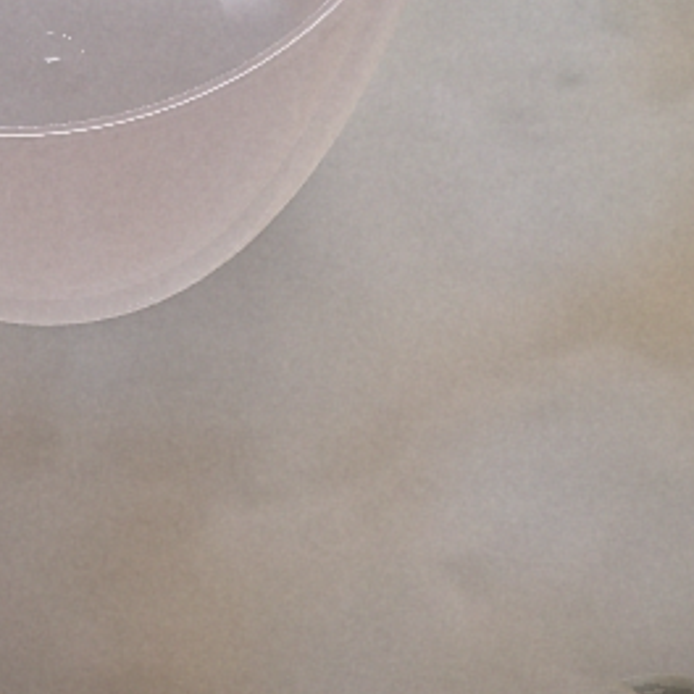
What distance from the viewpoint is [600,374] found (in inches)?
18.91

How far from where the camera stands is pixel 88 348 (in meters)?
0.480

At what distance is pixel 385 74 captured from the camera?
0.488 metres

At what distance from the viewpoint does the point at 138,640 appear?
47.2 cm

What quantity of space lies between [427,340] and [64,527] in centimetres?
4.1

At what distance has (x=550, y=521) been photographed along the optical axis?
0.476 metres

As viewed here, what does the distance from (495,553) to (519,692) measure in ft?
0.047

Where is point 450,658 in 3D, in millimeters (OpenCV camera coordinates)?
(10, 31, 472)

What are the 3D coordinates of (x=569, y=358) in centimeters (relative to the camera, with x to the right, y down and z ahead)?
(2.2, 0.1, 48.1)

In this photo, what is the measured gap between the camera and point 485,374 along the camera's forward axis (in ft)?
1.575

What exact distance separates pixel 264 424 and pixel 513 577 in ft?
0.096

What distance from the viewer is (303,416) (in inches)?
18.83

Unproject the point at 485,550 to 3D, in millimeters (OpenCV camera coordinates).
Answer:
(14, 20, 475)

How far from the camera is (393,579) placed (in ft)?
1.556

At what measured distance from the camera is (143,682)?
47.1cm

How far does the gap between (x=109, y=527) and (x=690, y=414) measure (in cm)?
5.9
